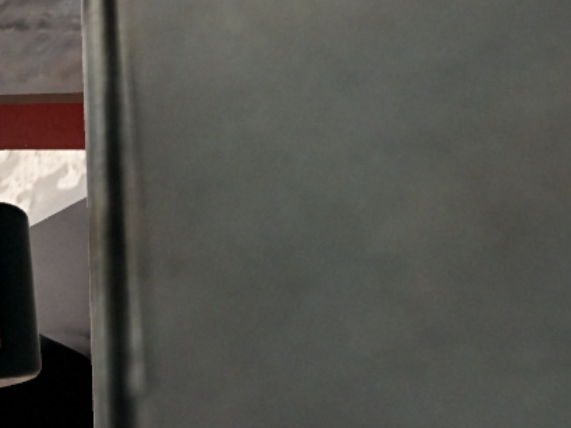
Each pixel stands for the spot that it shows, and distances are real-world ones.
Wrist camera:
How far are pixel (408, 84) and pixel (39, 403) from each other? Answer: 60.9 centimeters.
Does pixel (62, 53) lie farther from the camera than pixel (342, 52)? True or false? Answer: True.
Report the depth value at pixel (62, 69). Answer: 22.9 centimeters.
